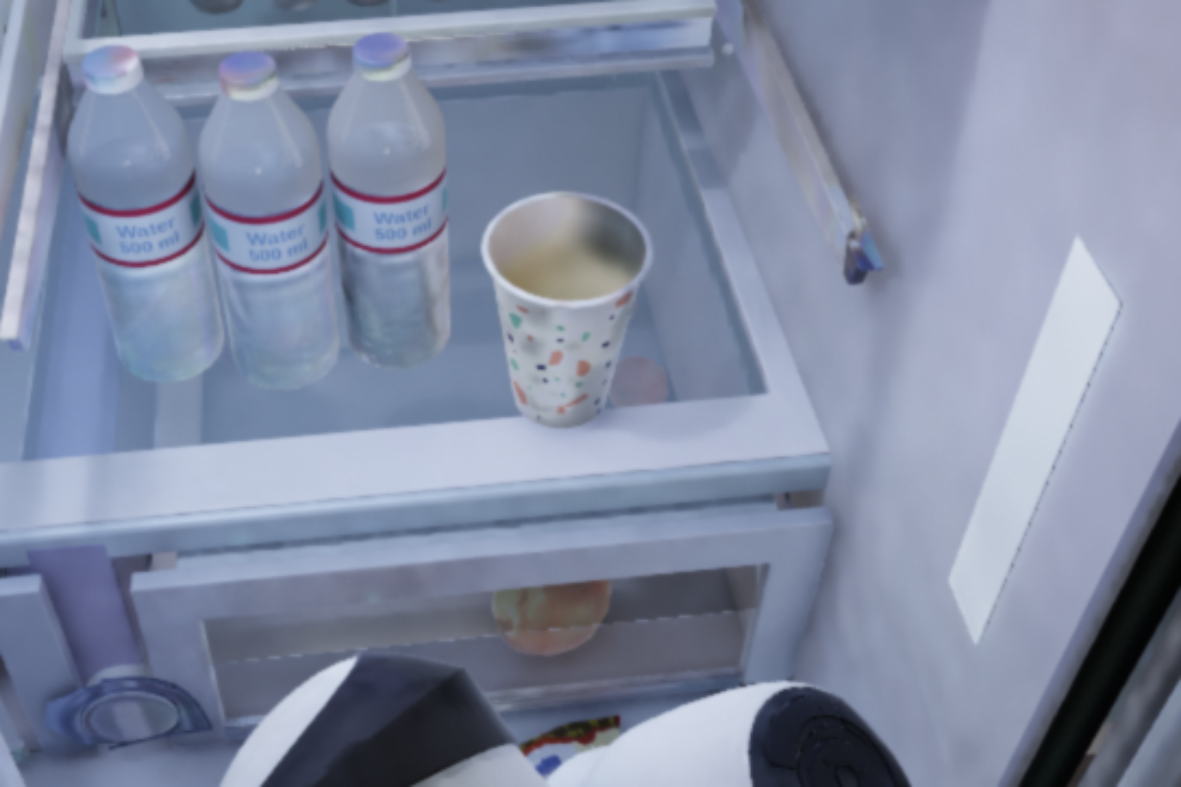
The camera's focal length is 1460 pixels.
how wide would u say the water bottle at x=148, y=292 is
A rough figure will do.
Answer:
Approximately 6 centimeters
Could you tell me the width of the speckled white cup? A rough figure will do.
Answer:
Approximately 8 centimeters
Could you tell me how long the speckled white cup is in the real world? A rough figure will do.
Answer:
Approximately 12 centimeters
